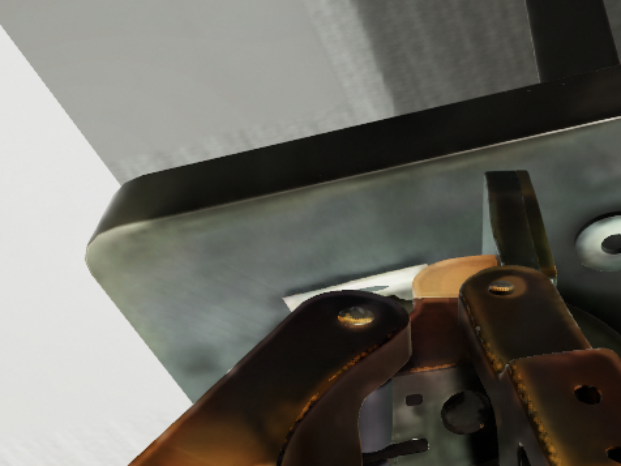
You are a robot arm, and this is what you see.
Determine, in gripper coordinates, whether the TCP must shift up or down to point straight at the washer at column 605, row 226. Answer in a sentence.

In the gripper frame, pointing straight at the washer at column 605, row 226 requires the gripper to move down.

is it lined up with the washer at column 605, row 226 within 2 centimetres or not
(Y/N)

N

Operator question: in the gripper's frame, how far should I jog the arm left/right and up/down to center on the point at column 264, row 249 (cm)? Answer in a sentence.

Aligning the claw with the point at column 264, row 249 in the tool frame takes 6.9 centimetres left and 4.1 centimetres down.

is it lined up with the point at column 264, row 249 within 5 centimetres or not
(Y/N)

N

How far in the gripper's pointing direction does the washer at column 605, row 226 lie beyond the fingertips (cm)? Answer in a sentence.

The remaining forward travel before the fingers are even with the washer at column 605, row 226 is 6.4 centimetres.

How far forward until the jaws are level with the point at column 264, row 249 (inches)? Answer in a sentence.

Along the tool axis, the point at column 264, row 249 sits beyond the tool tip by 2.7 inches.

